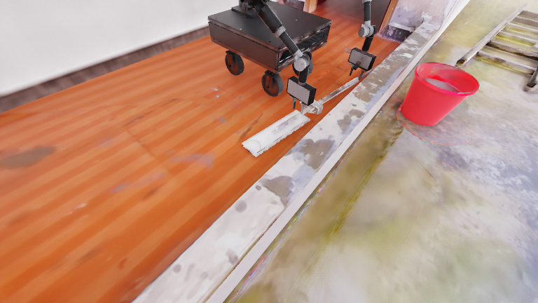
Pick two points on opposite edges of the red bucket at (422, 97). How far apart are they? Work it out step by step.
Physical size ≈ 35.3 cm
Opposite edges: (429, 126), (451, 65)
Size in the image = √((451 − 429)² + (126 − 65)²) = 65 px
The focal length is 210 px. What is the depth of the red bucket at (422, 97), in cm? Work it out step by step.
Distance from the camera = focal length × physical size / size in the image = 210 × 35.3 / 65 = 114.0 cm
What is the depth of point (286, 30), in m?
1.156
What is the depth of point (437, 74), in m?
1.271
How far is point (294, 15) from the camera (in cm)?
130.2
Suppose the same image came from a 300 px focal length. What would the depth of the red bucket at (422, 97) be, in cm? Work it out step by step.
Distance from the camera = focal length × physical size / size in the image = 300 × 35.3 / 65 = 162.9 cm
